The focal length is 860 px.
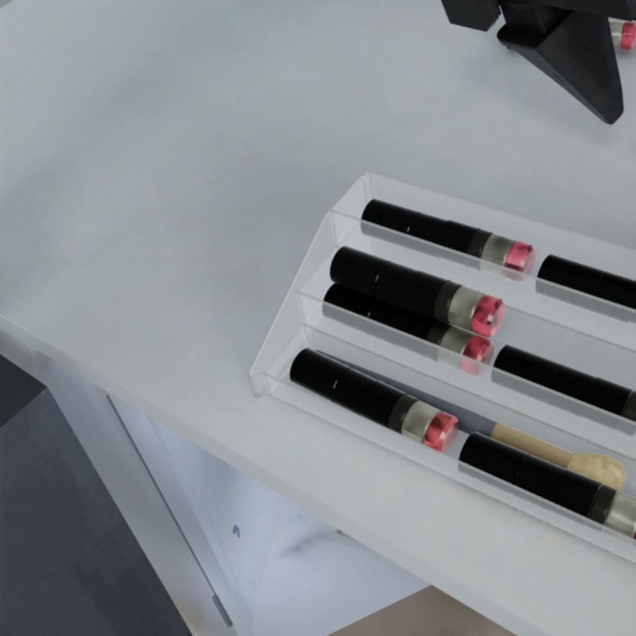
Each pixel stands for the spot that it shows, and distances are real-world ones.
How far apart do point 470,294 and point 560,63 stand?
13.0 centimetres

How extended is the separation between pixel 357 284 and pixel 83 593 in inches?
11.26

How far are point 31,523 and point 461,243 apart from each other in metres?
0.28

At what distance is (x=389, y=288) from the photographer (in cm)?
38.4

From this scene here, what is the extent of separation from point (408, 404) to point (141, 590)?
306 mm

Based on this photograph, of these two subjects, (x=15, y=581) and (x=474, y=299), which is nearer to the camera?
(x=474, y=299)

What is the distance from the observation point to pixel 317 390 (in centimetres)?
39.5

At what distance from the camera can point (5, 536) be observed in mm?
458

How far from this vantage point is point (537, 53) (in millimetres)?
403

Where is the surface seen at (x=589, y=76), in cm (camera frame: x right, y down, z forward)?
(13.4, -11.9, 42.3)

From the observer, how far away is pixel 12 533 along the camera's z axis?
46.1 cm

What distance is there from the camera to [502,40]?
0.41 m

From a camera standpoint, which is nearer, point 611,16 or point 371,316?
point 611,16

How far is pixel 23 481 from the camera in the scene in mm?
453

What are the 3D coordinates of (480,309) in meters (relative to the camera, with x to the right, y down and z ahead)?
(0.069, -0.004, 0.362)

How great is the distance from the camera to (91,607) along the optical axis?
1.796 ft

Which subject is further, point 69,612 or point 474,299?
point 69,612
